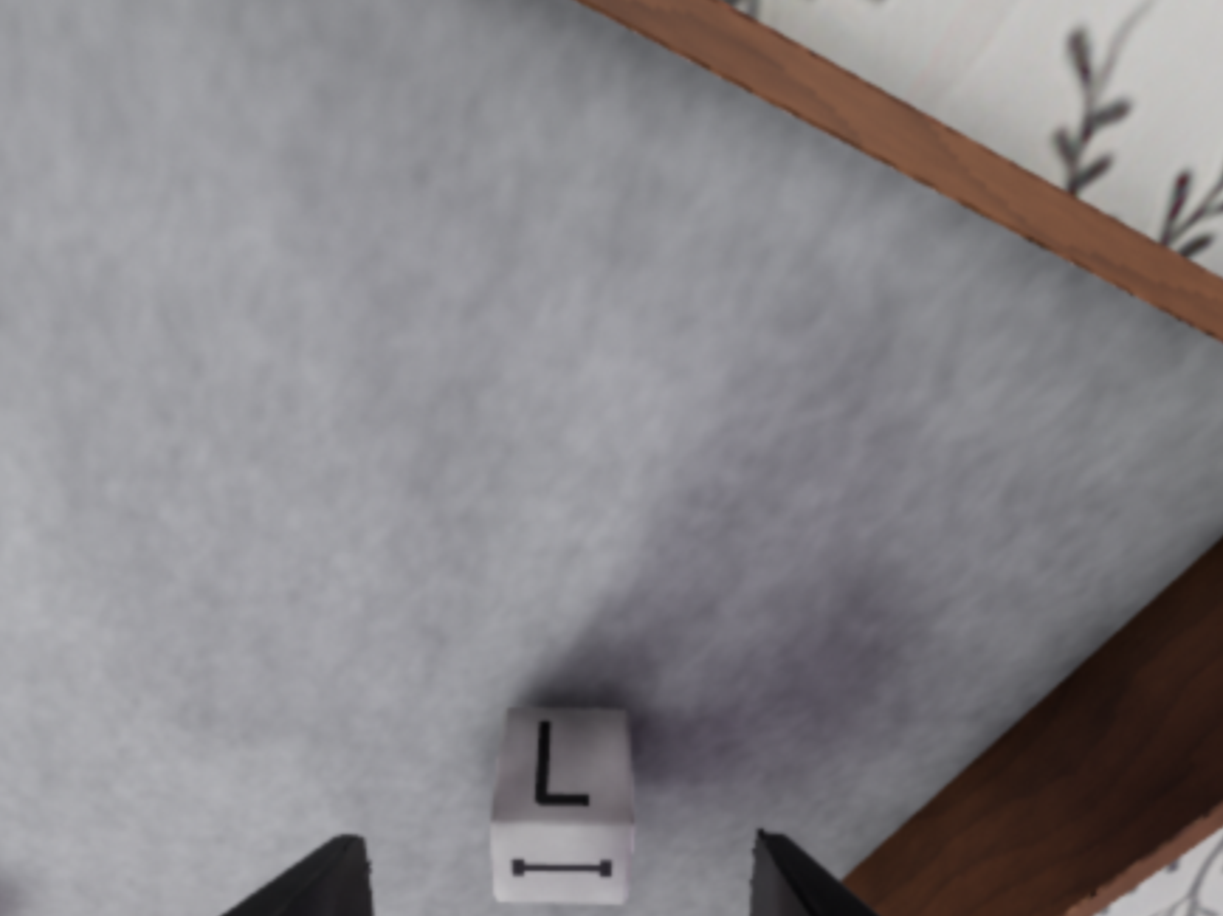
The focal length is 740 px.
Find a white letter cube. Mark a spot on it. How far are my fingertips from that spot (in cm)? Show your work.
Where the fingertips would meet: pixel (559, 881), depth ≈ 9.6 cm
White letter cube: pixel (556, 852), depth ≈ 10.3 cm
Ahead = object depth - fingertip depth = 10.3 - 9.6 = 0.7 cm
Right of the fingertips ≈ -0.1 cm
Down from the fingertips ≈ 0.0 cm
Total distance = sqrt(ahead^2 + right^2 + down^2) = sqrt(0.7^2 + (-0.1)^2 + 0.0^2) = 0.7 cm
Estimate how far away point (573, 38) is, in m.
0.072
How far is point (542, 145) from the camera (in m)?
0.076
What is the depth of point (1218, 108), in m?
0.080
